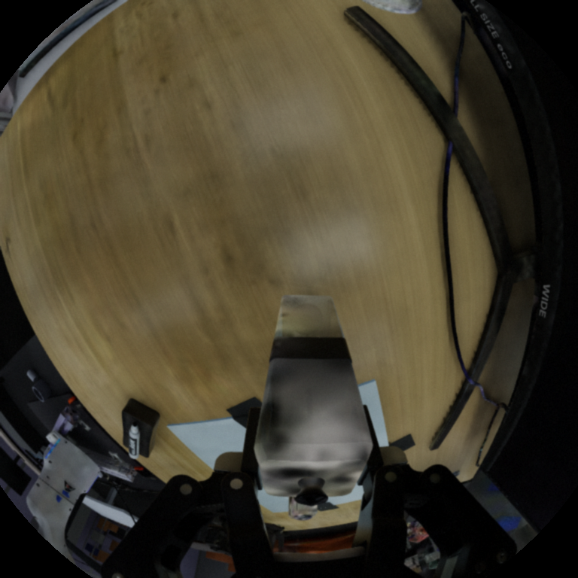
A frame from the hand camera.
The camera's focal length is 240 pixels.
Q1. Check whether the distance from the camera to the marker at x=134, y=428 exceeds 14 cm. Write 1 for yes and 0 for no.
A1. 1

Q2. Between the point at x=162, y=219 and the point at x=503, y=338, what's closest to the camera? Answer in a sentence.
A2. Between the point at x=503, y=338 and the point at x=162, y=219, the nearer to the camera turns out to be the point at x=162, y=219.

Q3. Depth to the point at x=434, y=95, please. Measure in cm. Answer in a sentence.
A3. From where the picture was taken, the point at x=434, y=95 is about 13.4 cm away.

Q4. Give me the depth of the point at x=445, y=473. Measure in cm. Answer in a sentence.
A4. The estimated depth of the point at x=445, y=473 from the camera is 6.0 cm.

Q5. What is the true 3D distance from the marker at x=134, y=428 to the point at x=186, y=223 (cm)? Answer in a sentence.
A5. The estimated distance from the point at x=186, y=223 to the marker at x=134, y=428 is 27.9 cm.

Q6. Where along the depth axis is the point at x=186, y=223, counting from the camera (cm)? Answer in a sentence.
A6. The distance between the camera and the point at x=186, y=223 comes out to 19.2 cm.

